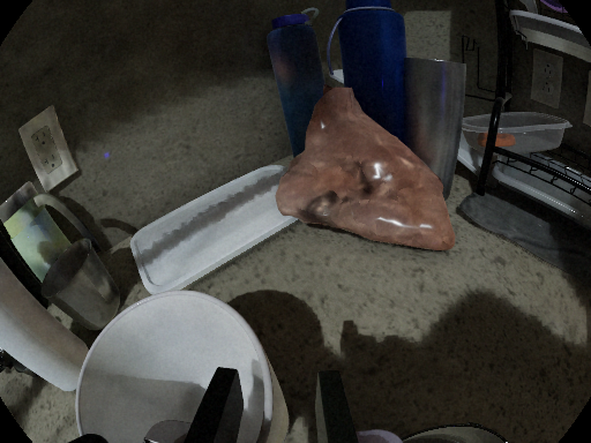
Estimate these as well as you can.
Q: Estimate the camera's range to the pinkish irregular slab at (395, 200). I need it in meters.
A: It's roughly 0.229 m from the lens.
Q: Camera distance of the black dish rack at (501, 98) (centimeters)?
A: Roughly 21.7 cm.
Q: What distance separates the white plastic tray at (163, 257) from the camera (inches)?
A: Roughly 10.1 in from the viewpoint.
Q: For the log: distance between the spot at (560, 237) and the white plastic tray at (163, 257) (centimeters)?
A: It's about 52.8 cm.
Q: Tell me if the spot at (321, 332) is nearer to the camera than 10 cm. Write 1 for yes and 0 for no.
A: 0
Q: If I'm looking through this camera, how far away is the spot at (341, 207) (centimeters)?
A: The spot at (341, 207) sits about 24.5 cm away.
